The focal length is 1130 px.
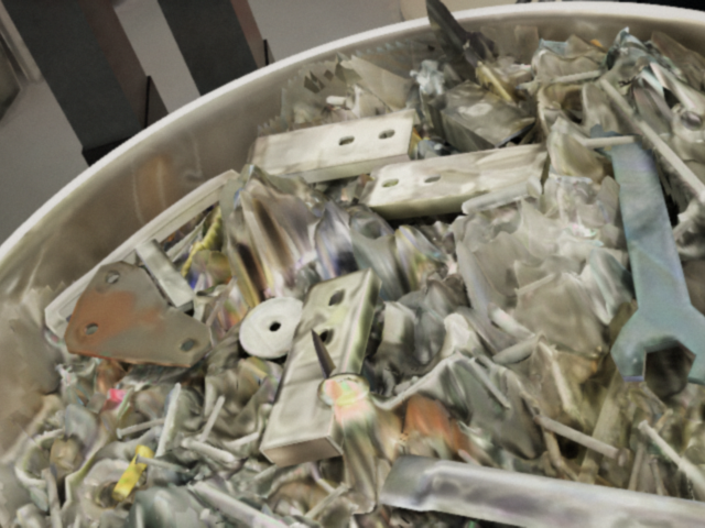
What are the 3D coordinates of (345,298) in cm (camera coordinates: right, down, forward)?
(-0.2, 0.9, 29.3)

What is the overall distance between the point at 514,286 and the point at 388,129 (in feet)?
0.276

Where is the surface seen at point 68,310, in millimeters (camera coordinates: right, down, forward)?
(-85, 14, 341)

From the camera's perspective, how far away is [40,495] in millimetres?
309

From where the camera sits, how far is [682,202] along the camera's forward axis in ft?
0.932

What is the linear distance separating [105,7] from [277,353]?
568mm

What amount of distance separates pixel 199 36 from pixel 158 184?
420 mm

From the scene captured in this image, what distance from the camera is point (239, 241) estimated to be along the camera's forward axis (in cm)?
30.7

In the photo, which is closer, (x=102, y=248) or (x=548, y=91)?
(x=548, y=91)

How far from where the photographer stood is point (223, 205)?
329 millimetres

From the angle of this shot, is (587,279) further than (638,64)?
No

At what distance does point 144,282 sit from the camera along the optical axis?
1.052 ft

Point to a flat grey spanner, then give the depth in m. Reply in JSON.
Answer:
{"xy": [657, 316], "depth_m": 0.255}

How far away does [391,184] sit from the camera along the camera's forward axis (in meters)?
0.331

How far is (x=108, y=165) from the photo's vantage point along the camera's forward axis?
0.360m

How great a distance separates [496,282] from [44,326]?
14.3 cm

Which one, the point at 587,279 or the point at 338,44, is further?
the point at 338,44

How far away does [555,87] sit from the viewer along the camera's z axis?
0.316 meters
